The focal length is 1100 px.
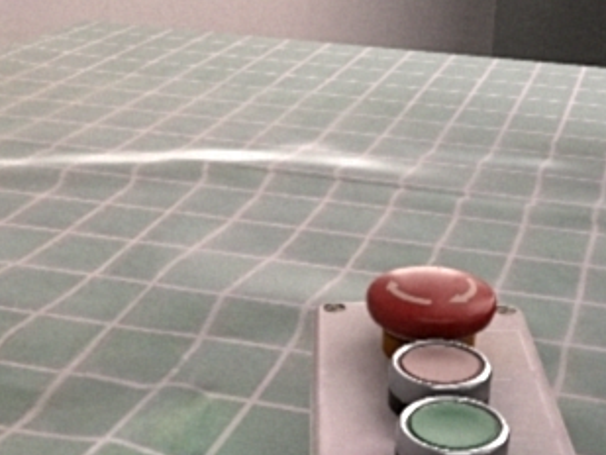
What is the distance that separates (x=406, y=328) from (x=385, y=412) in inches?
1.00

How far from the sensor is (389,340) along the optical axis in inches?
12.23

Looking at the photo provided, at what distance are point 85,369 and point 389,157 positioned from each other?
1.015 feet

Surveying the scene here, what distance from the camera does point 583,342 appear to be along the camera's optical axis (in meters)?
0.460

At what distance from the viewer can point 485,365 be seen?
0.284 m

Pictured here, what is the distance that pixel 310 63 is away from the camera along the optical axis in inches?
36.35

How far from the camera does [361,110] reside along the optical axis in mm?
793

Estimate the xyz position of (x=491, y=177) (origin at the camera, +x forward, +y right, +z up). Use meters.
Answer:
(0.661, 0.113, 0.030)

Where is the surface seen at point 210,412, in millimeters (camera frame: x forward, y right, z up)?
(405, -34, -69)

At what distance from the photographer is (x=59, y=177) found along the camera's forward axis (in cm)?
65.0

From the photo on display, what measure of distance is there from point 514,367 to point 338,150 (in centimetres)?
41.0

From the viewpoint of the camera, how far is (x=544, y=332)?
0.469 meters

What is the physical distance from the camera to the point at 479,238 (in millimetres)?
570

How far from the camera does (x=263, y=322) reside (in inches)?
18.74

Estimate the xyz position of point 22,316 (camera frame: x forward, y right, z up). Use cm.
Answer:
(48.0, -12.0, -3.9)
